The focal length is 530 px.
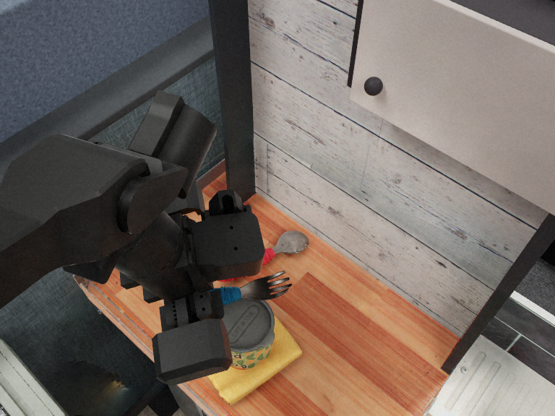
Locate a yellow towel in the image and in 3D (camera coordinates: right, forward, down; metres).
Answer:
(233, 391), at (-0.047, 0.560, 0.195)

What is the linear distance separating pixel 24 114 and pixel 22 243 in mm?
349

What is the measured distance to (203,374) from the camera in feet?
1.431

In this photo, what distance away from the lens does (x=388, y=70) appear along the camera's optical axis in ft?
1.218

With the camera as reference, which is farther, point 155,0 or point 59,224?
point 155,0

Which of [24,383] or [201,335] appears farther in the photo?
[24,383]

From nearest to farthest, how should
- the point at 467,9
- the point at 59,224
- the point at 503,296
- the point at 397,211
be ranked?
the point at 59,224 → the point at 467,9 → the point at 503,296 → the point at 397,211

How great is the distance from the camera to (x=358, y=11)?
0.365m

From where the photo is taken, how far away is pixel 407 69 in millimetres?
359

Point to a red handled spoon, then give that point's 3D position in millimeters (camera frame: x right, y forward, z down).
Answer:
[300,244], at (29, 680, 47)

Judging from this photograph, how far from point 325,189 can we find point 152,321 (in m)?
0.259

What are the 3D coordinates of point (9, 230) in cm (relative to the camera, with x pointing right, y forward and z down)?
(-12.9, 25.3, 1.1)

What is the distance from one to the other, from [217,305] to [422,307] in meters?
0.278

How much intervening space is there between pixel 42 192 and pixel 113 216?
4.1 centimetres

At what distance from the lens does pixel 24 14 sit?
0.492m

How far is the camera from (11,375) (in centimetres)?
58.9

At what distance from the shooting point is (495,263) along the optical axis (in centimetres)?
49.4

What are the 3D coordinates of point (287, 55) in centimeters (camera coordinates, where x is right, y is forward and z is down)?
(0.9, 51.3, -14.9)

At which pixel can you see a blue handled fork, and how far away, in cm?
[253,292], 55.5 cm

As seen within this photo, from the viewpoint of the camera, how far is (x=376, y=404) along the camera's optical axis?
572 mm
